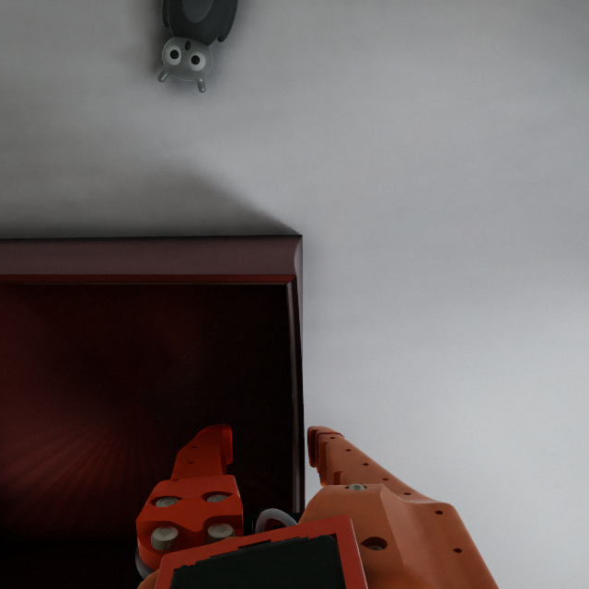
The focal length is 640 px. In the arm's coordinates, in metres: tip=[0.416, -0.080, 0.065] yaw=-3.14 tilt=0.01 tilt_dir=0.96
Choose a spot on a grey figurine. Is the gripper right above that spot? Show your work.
Grey figurine: at (188, 46)
Going straight down, the gripper lands at: (264, 399)
Offset right in the image ≈ -0.025 m
Offset up in the image ≈ 0.119 m
Image right, in the arm's axes = (cos(yaw), sin(yaw)) = (cos(-3.14), sin(-3.14)) = (-1.000, -0.002)
Image up, in the arm's axes = (-sin(yaw), cos(yaw)) = (0.002, -1.000)
Move = offset right × image right + offset up × image up = -0.025 × (-1.000, -0.002) + 0.119 × (0.002, -1.000) = (0.025, -0.119) m
Goal = tip + move = (0.416, -0.080) + (0.025, -0.119) = (0.441, -0.199) m
Length of the move = √(0.025² + (-0.119)²) = 0.122 m
Lined up (within 0.02 m)? 0.122 ≥ 0.02, so no
